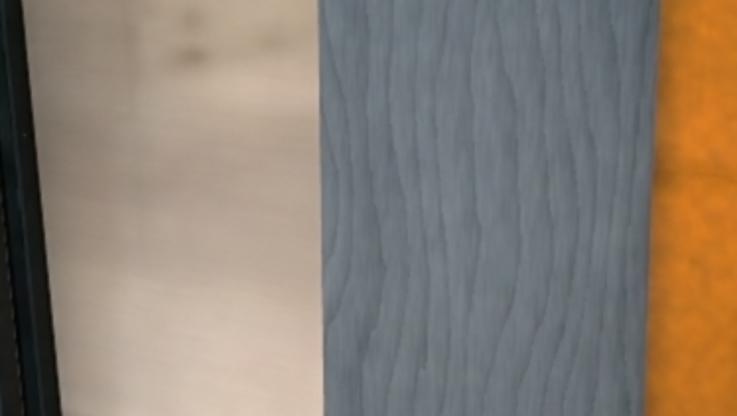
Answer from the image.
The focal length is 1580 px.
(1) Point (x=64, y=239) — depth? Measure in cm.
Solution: approx. 44.6 cm
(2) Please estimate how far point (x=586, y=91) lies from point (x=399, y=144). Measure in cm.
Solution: approx. 3.7 cm
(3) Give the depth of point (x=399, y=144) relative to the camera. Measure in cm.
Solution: approx. 24.3 cm
